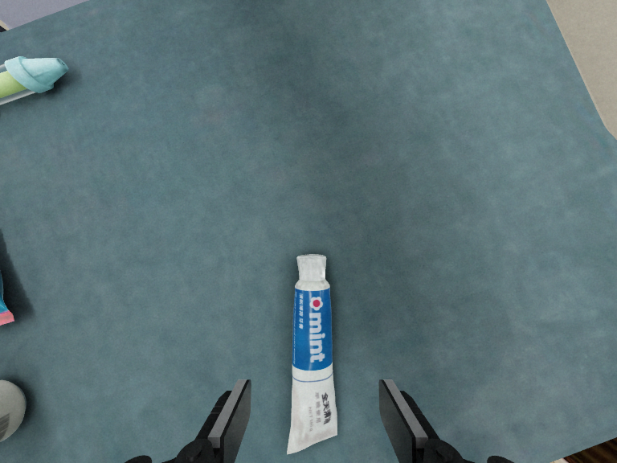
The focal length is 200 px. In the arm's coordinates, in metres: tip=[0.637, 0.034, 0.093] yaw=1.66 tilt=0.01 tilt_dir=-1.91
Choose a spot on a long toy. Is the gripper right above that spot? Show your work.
Long toy: at (25, 76)
Where the gripper would land: (313, 333)
Error right in the picture ≈ -0.323 m
Error up in the picture ≈ 0.275 m
Picture right, in the arm's axes = (cos(yaw), sin(yaw)) = (cos(1.66), sin(1.66)) = (-0.089, 0.996)
Picture up, in the arm's axes = (-sin(yaw), cos(yaw)) = (-0.996, -0.089)
Move = error right × picture right + error up × picture up = -0.323 × (-0.089, 0.996) + 0.275 × (-0.996, -0.089) = (-0.245, -0.346) m
New position = tip + move = (0.637, 0.034) + (-0.245, -0.346) = (0.392, -0.312) m
Distance to move = √((-0.245)² + (-0.346)²) = 0.424 m
Lined up (within 0.02 m)? 0.424 ≥ 0.02, so no
